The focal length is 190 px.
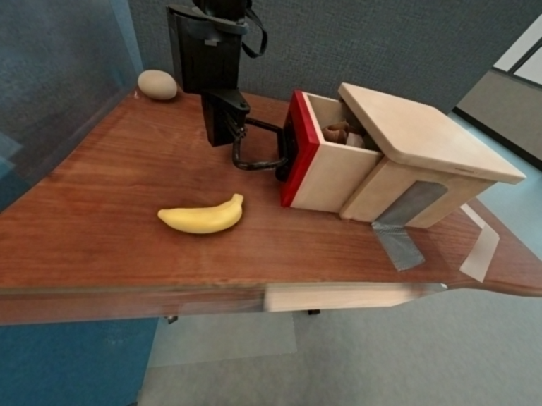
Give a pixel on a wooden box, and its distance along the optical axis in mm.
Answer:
(446, 149), 173 mm

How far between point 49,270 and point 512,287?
456 mm

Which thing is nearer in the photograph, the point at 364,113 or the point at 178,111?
the point at 364,113

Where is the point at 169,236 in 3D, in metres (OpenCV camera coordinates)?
(-0.089, 0.029, 0.168)

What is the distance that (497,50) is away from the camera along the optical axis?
0.39 metres

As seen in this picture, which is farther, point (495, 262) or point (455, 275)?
point (495, 262)

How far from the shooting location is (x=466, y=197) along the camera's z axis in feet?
0.68

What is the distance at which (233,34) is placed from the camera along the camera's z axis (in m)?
0.14

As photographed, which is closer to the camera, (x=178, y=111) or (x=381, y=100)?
(x=381, y=100)

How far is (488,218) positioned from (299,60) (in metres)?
0.43

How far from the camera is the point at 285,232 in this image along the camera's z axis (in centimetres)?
19.9

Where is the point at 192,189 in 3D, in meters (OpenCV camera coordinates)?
(-0.085, -0.015, 0.207)

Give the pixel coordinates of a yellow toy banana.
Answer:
[219, 218]

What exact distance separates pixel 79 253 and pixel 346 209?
23.9 centimetres

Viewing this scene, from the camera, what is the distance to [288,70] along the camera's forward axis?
1.254 ft

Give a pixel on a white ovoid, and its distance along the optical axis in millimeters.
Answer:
(154, 82), 280 millimeters

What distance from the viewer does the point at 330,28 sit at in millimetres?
339

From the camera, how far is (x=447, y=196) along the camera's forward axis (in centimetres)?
20.3

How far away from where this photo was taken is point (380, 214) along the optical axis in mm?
222

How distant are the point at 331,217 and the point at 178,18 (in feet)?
0.70
